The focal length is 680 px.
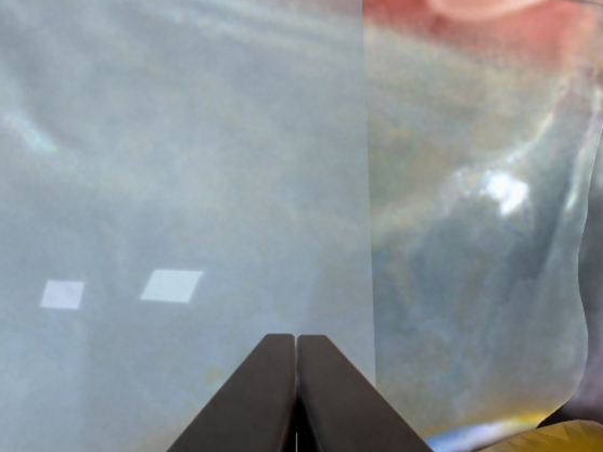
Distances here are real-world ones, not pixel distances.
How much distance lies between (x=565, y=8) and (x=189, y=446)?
5.90 inches

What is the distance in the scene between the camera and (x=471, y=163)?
0.580 feet

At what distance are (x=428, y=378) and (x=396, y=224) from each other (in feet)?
0.14

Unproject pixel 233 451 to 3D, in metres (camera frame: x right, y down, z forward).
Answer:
(-0.006, 0.021, 0.064)

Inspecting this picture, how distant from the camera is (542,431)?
0.18m

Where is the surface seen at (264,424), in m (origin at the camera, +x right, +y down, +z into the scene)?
(-0.004, 0.020, 0.069)

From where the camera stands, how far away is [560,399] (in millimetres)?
185

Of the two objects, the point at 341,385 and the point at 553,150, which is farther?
the point at 553,150

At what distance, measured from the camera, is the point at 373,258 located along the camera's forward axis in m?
0.18

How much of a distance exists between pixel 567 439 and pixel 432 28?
11.1 centimetres

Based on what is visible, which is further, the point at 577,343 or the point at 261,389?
the point at 577,343

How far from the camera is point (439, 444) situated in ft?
0.62

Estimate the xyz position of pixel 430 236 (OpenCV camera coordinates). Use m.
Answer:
(0.033, 0.003, 0.179)

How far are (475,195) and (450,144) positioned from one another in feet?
0.05

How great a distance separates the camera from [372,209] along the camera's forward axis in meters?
0.18

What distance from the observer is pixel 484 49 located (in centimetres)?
17.2

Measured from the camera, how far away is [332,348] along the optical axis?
0.290ft

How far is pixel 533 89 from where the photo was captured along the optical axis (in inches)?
6.84

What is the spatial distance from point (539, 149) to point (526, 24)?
31mm

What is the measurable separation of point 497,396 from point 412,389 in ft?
0.07

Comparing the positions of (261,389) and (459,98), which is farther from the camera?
(459,98)
